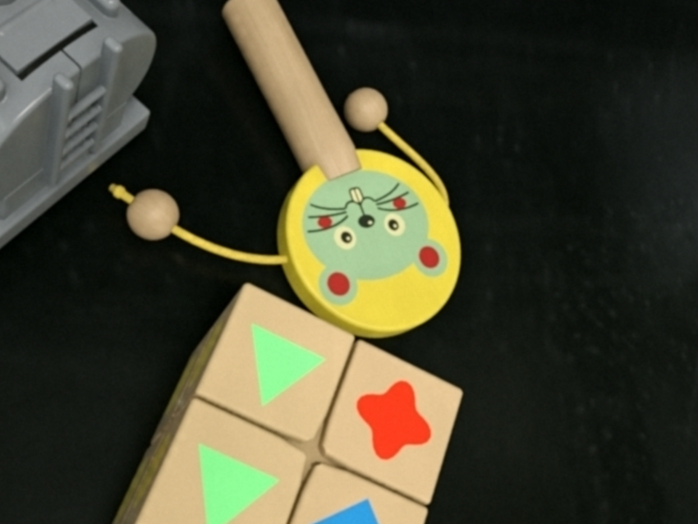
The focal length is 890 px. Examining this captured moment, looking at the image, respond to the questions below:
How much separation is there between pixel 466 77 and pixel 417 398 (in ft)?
0.44

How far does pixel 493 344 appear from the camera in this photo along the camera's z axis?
24.5 centimetres

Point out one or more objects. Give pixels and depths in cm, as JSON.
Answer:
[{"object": "yellow rattle drum", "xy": [390, 277], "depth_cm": 23.0}]

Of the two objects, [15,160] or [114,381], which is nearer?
[15,160]

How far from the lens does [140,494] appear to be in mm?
162

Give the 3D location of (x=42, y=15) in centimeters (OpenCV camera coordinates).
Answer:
(-5.4, -4.4, 15.7)

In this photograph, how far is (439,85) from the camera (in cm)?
27.1

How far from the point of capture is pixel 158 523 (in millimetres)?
150

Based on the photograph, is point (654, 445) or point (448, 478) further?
point (654, 445)

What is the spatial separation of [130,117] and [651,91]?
186 mm

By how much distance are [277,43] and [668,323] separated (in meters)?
0.14

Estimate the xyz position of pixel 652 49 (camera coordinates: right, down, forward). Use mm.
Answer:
(107, -75, 311)

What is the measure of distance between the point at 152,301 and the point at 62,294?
21 mm

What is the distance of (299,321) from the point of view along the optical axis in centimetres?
17.3

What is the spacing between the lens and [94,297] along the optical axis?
0.21 m

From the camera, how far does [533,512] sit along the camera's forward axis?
231mm

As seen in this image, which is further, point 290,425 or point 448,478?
point 448,478

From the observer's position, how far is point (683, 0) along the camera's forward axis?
0.33 m
